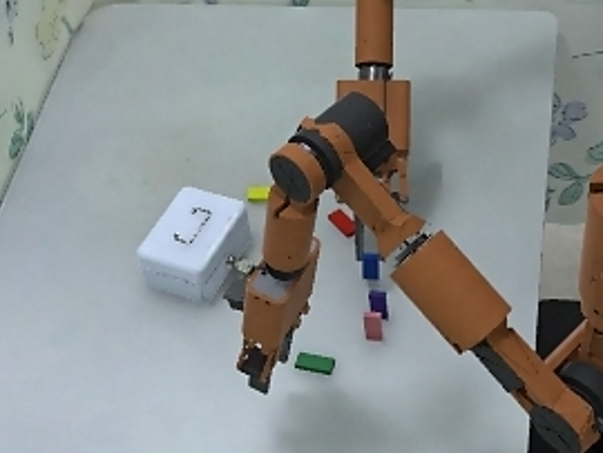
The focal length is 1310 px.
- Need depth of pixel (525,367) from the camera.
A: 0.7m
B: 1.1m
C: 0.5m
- B
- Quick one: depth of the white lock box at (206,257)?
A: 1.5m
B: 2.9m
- A
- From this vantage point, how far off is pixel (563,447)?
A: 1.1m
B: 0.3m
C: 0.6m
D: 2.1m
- A
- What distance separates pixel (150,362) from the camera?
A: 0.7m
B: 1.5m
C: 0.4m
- B
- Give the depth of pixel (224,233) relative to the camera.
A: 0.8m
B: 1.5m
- B
